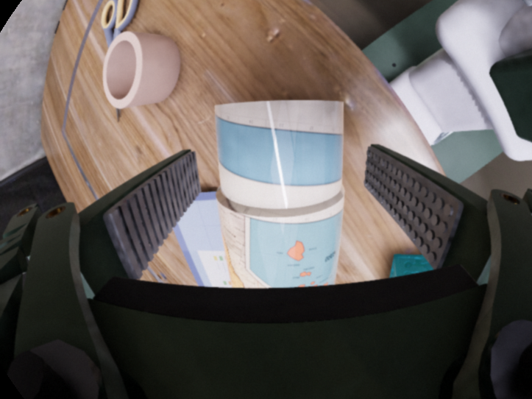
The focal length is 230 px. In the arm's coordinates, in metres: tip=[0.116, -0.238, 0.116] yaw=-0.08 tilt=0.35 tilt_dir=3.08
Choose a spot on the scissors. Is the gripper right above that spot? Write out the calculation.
Scissors: at (106, 27)
Spot straight below the gripper: (307, 140)
Error right in the picture ≈ -0.272 m
Error up in the picture ≈ 0.178 m
Picture right, in the arm's axes = (cos(yaw), sin(yaw)) = (cos(-0.08), sin(-0.08)) = (0.997, -0.080)
Picture up, in the arm's axes = (-sin(yaw), cos(yaw)) = (0.080, 0.997)
Move = error right × picture right + error up × picture up = -0.272 × (0.997, -0.080) + 0.178 × (0.080, 0.997) = (-0.257, 0.199) m
New position = tip + move = (0.116, -0.238) + (-0.257, 0.199) = (-0.141, -0.039) m
Length of the move = √((-0.257)² + 0.199²) = 0.325 m
Lined up (within 0.02 m)? 0.325 ≥ 0.02, so no
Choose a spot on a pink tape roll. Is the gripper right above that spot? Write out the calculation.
Pink tape roll: at (137, 66)
Spot straight below the gripper: (307, 140)
Error right in the picture ≈ -0.136 m
Error up in the picture ≈ 0.079 m
Picture right, in the arm's axes = (cos(yaw), sin(yaw)) = (cos(-0.08), sin(-0.08)) = (0.997, -0.080)
Picture up, in the arm's axes = (-sin(yaw), cos(yaw)) = (0.080, 0.997)
Move = error right × picture right + error up × picture up = -0.136 × (0.997, -0.080) + 0.079 × (0.080, 0.997) = (-0.129, 0.090) m
New position = tip + move = (0.116, -0.238) + (-0.129, 0.090) = (-0.013, -0.148) m
Length of the move = √((-0.129)² + 0.090²) = 0.157 m
Lined up (within 0.02 m)? 0.157 ≥ 0.02, so no
